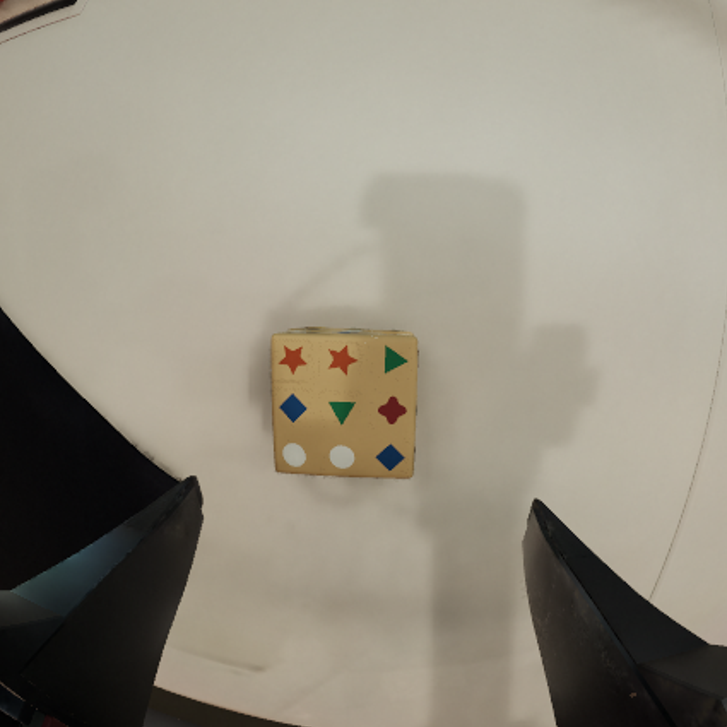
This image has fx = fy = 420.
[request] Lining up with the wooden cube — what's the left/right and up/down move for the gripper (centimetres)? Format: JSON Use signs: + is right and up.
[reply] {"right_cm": -1.5, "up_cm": 0.6}
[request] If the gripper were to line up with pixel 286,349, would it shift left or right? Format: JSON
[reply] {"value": "left"}
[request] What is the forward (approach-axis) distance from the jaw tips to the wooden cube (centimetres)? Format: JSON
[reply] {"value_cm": 6.3}
